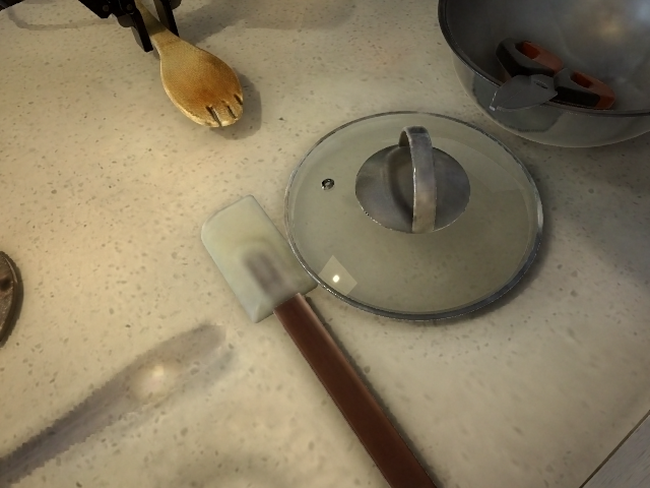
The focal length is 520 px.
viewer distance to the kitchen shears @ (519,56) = 14.2 inches
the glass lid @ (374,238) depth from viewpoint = 12.6 inches
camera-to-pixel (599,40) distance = 16.4 inches
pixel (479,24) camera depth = 16.3 inches
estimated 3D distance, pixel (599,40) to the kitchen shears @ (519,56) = 4.3 inches
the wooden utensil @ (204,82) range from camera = 16.2 inches
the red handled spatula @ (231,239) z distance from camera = 13.8 inches
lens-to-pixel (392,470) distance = 10.4 inches
